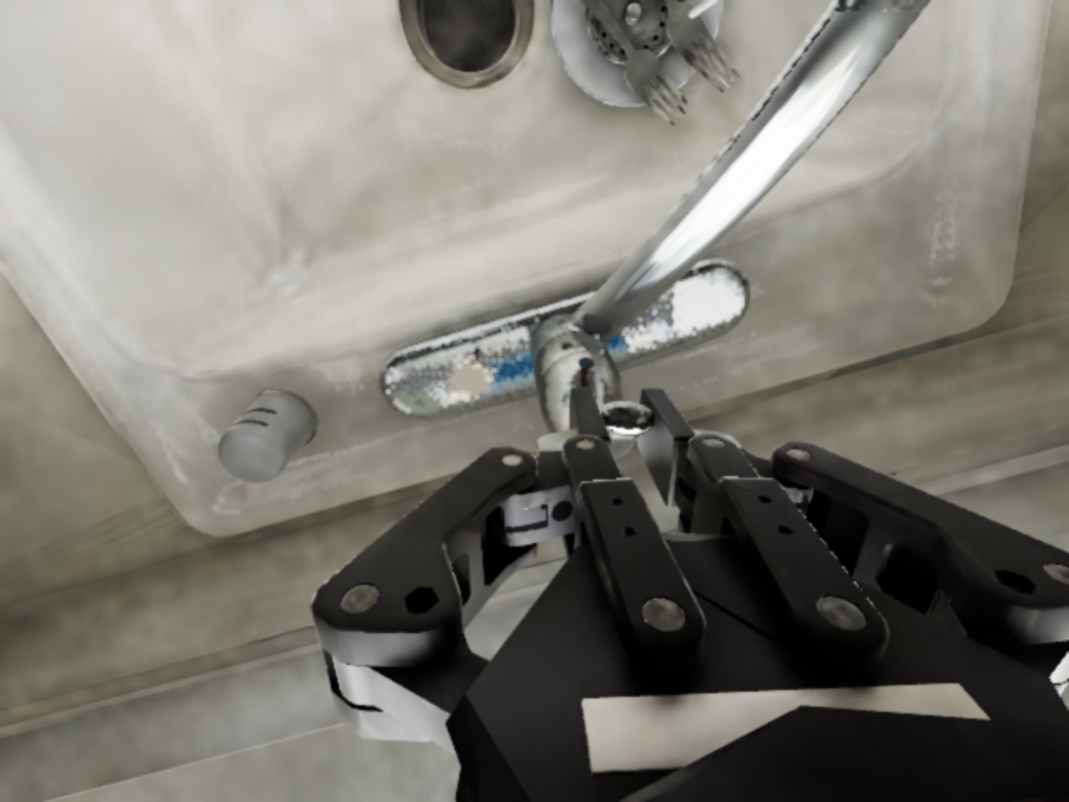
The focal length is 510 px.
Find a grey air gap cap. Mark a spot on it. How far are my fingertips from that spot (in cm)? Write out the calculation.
Where the fingertips would meet: pixel (614, 416), depth ≈ 17.1 cm
Grey air gap cap: pixel (286, 420), depth ≈ 32.7 cm
Ahead = object depth - fingertip depth = 32.7 - 17.1 = 15.6 cm
Right of the fingertips ≈ -18.5 cm
Down from the fingertips ≈ 0.7 cm
Distance = √(ahead² + right² + down²) = √(15.6² + (-18.5)² + 0.7²) = 24.2 cm
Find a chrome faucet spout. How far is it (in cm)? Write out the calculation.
Location: (764, 157)
Opposite edges: (723, 145), (773, 187)
Apparent span = √((773 - 723)² + (187 - 145)²) = 65 px
Real span ≈ 2.7 cm
Depth = focal length × real span / apparent span = 510 × 2.7 / 65 = 21.2 cm
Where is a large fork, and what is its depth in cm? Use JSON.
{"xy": [690, 32], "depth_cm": 41.3}
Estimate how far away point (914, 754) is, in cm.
3.7
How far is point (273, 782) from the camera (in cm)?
24.3
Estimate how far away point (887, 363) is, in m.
0.39
